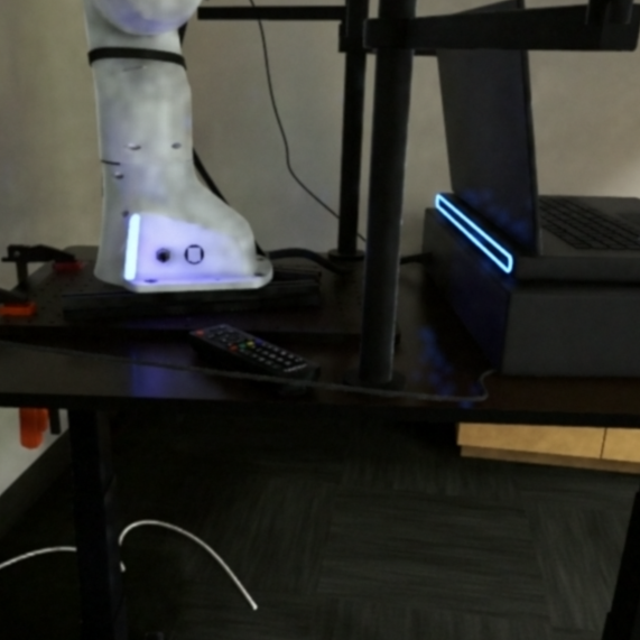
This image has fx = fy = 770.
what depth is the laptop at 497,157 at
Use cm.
87.2 centimeters
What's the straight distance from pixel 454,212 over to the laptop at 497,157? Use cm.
18.5 centimeters
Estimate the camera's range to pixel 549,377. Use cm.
79.7 centimeters
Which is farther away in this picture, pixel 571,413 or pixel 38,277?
pixel 38,277
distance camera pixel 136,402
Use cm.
71.0 centimeters
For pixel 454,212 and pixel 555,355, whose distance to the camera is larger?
pixel 454,212
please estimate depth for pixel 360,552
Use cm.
183.9 centimeters
